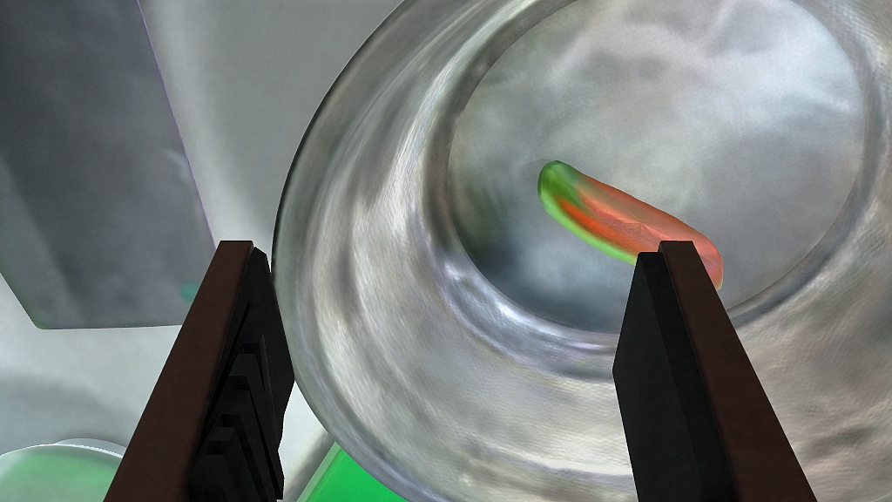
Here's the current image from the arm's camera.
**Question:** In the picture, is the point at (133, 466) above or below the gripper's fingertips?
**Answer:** Below.

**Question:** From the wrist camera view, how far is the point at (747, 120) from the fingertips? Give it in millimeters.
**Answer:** 161 mm.

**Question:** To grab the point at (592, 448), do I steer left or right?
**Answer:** Right.

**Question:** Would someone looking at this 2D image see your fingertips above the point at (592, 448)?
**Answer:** Yep.

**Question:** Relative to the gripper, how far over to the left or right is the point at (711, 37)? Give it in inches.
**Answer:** Right by 2.9 in.

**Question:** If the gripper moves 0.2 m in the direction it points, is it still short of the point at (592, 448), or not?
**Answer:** Nope.

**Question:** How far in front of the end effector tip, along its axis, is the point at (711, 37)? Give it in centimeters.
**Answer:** 12.7 cm.

